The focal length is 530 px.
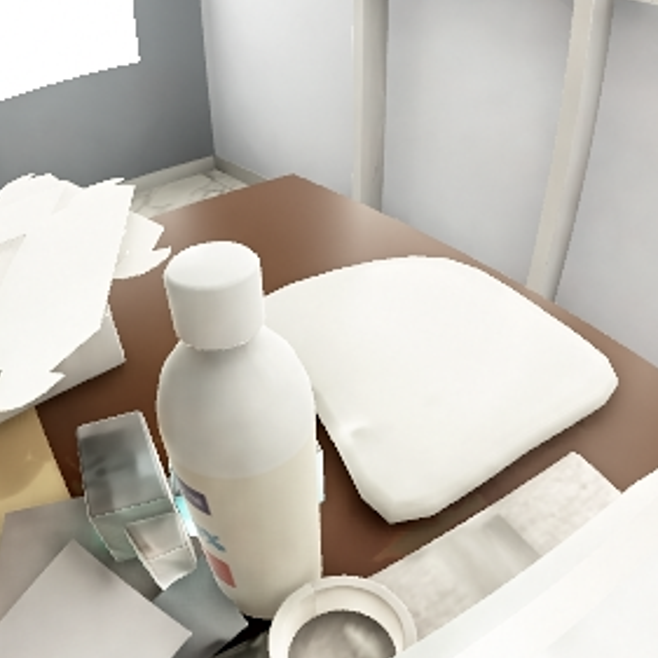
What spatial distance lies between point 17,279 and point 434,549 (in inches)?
11.22

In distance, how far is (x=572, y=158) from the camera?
1.19m

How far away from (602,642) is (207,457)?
129 millimetres

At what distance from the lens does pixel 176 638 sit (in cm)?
18.9

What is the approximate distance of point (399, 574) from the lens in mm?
240

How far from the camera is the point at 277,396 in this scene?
0.500 ft

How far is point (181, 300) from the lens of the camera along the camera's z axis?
5.31 inches

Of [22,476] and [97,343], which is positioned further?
[97,343]

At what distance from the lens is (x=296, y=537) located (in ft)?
0.62

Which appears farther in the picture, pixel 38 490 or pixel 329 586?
pixel 38 490

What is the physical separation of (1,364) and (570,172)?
132.9 cm

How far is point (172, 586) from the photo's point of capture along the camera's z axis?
22.4cm

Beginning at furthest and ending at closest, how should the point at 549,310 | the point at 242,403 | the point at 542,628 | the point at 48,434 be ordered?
the point at 549,310 → the point at 48,434 → the point at 242,403 → the point at 542,628

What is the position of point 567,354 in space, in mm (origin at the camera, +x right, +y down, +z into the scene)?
(177, 15, 363)

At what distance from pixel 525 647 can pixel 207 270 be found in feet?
0.43

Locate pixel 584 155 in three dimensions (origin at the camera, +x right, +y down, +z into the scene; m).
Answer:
(0.659, -0.472, 1.223)

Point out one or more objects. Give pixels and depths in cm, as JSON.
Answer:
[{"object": "white bottle", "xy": [223, 457], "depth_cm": 15.0}, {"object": "white cutout", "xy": [71, 263], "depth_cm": 28.1}]

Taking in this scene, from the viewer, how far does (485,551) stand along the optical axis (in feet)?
0.82
